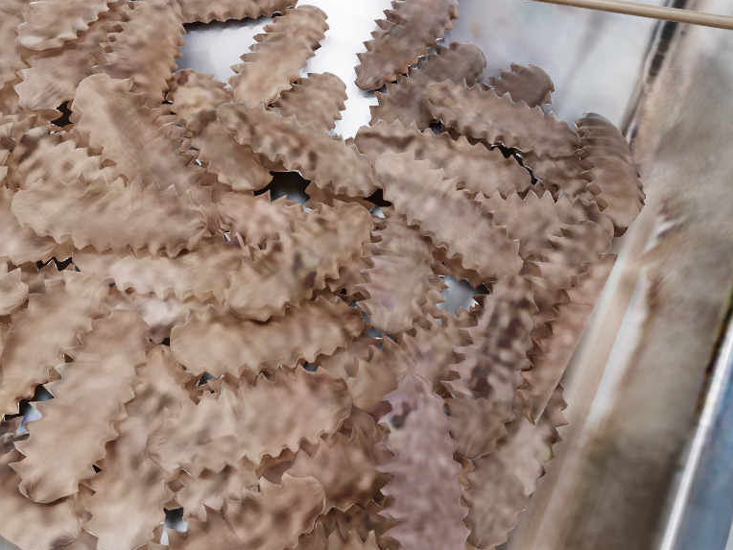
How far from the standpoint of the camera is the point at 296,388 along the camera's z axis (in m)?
0.135

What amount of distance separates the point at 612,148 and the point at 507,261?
0.167 feet

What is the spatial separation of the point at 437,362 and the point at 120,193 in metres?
0.081

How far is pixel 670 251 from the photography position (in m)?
0.148

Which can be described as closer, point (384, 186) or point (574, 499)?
point (574, 499)

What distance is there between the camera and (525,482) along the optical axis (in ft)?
0.452

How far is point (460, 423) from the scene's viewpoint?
0.138m

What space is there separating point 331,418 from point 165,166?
7.1 centimetres

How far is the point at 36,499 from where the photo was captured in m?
0.119

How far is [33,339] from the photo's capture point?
0.133 m

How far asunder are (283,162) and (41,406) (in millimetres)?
74

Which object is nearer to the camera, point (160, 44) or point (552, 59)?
point (160, 44)

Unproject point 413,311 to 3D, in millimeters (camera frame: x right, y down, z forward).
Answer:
(11, 9, 146)

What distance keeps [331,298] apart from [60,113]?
0.084 m

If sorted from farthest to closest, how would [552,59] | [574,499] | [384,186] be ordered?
[552,59], [384,186], [574,499]

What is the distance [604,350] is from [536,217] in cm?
3.7

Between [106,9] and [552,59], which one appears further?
[552,59]

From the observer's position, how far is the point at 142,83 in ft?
0.499

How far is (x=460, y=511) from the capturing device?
131 millimetres

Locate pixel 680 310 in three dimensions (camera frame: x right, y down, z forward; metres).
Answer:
(0.068, 0.008, 0.134)

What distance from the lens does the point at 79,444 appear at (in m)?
0.122

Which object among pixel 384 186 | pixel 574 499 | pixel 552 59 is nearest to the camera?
pixel 574 499

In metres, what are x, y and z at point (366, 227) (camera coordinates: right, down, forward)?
(0.000, -0.012, 0.151)
